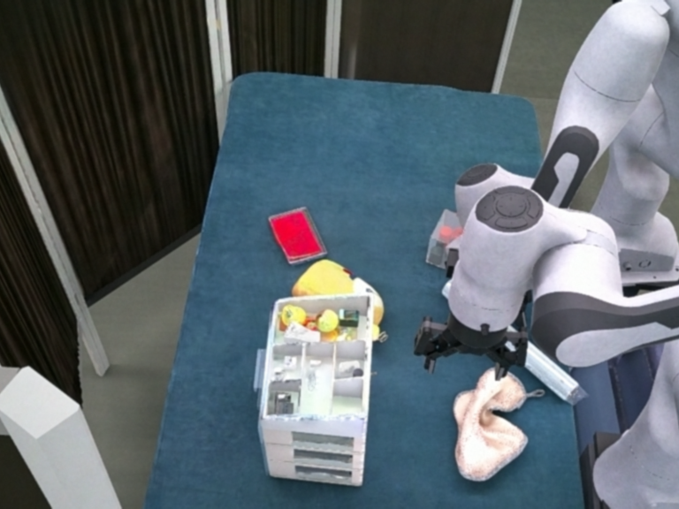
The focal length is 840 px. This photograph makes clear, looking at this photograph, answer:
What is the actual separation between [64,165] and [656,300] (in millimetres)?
1328

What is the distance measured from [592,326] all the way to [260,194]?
100.7 cm

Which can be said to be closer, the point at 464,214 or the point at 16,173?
the point at 464,214

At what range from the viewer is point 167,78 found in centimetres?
183.9

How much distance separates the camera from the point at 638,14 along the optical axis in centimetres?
108.3

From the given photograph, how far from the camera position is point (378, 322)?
1.514 m

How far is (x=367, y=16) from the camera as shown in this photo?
2.338 m

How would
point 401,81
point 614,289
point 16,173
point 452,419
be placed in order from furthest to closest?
point 401,81 → point 16,173 → point 452,419 → point 614,289

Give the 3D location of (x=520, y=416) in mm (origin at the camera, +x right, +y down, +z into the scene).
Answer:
(313, 281, 1446)

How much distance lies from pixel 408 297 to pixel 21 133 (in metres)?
0.817

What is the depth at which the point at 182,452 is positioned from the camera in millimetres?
1382

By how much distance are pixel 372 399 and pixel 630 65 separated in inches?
27.46

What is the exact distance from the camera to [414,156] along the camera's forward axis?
1827mm

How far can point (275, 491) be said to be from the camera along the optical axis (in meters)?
1.346

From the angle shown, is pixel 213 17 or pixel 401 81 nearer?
pixel 213 17

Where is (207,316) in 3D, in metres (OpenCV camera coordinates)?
(-0.240, 0.113, 1.546)

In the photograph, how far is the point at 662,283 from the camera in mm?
1622

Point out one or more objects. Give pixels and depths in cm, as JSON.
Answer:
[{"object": "red flat case", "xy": [300, 224], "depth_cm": 167.6}, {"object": "long white roll", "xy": [550, 375], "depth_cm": 146.0}, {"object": "speckled cream towel", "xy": [479, 402], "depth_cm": 138.2}, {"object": "white storage box", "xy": [306, 444], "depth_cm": 124.8}]
